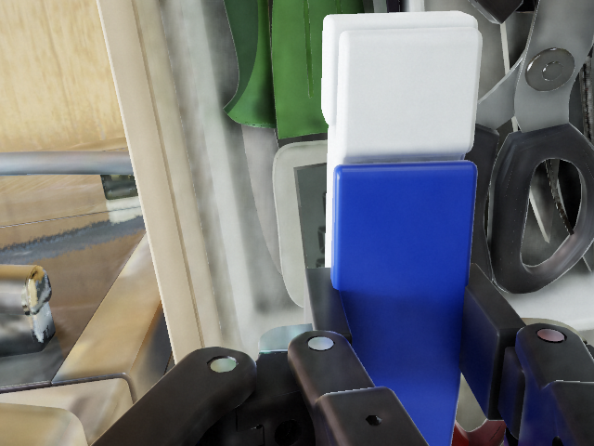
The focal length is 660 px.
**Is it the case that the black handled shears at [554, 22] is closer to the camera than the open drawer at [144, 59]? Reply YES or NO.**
NO

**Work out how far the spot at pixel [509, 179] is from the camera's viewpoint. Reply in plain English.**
In camera coordinates, the spot at pixel [509, 179] has a depth of 29.5 centimeters.

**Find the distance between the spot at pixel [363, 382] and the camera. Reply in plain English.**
In camera coordinates, the spot at pixel [363, 382] has a depth of 11.2 centimeters.

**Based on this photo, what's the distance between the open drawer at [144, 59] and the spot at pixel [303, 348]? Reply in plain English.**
The open drawer at [144, 59] and the spot at pixel [303, 348] are 13.7 centimeters apart.

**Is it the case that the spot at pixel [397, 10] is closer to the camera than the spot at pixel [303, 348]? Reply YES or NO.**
NO

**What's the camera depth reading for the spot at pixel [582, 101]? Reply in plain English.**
Relative to the camera, the spot at pixel [582, 101] sits at a depth of 30.6 centimeters.

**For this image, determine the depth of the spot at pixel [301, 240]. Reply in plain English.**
The spot at pixel [301, 240] appears at a camera distance of 31.6 centimeters.

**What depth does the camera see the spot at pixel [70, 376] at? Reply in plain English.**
The distance between the camera and the spot at pixel [70, 376] comes out to 29.6 centimeters.

